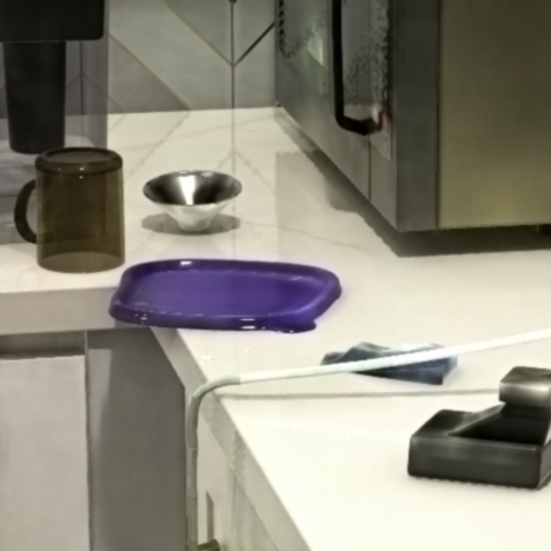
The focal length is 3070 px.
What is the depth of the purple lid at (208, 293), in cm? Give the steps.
Actual size ≈ 17.2 cm
Edges: (115, 290), (337, 298)
Size in pixels = √((337 − 115)² + (298 − 290)²) = 222 px
Distance = focal length × actual size ÷ size in pixels = 3070 × 17.2 ÷ 222 = 237.9 cm
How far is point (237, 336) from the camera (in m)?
2.297
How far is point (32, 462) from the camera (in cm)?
247.0
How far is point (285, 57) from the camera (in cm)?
292.4
